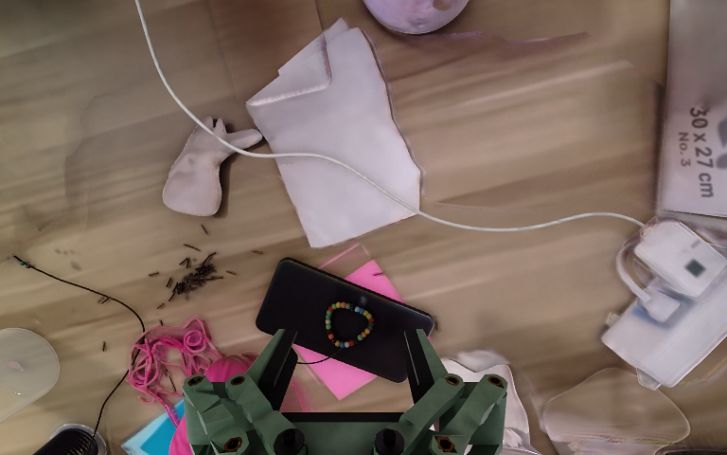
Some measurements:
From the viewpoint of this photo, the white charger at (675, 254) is 24.5 centimetres away.
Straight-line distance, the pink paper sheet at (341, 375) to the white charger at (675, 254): 32.4 centimetres.
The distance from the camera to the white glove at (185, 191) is 24.9 centimetres.
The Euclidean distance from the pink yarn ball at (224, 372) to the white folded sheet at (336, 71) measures 28.8 centimetres.
